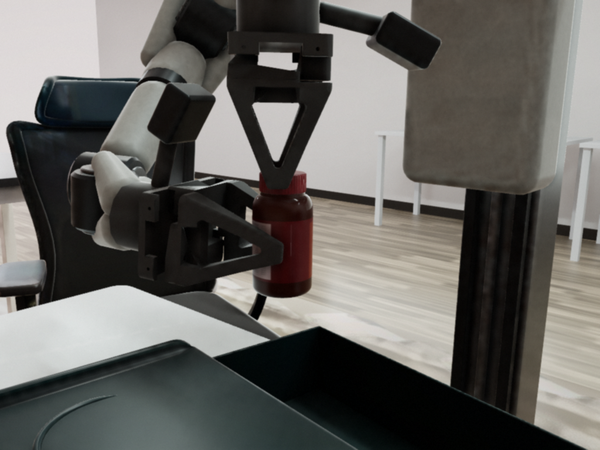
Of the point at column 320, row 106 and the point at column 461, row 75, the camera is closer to the point at column 320, row 106.
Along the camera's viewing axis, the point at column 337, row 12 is 389 millimetres out.
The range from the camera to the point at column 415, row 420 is 397 millimetres.
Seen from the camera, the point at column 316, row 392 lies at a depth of 470 millimetres.
